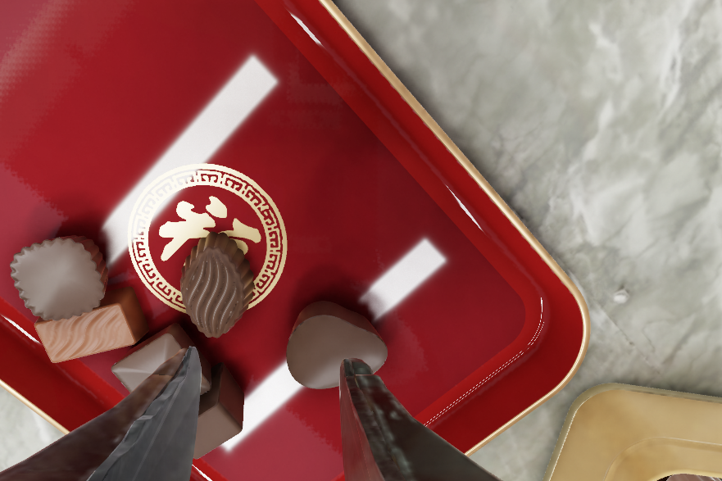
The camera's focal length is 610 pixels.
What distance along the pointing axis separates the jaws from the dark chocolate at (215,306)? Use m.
approx. 0.049 m
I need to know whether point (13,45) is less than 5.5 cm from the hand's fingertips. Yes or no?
no
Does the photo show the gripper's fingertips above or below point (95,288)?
below
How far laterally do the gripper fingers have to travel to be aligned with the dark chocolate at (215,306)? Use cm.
left: 2.1 cm
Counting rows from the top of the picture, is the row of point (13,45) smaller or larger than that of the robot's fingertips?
smaller
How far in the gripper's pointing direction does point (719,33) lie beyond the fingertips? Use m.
approx. 0.101 m
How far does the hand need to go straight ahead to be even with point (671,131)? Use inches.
approx. 3.4 in
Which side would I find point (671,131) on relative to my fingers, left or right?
right
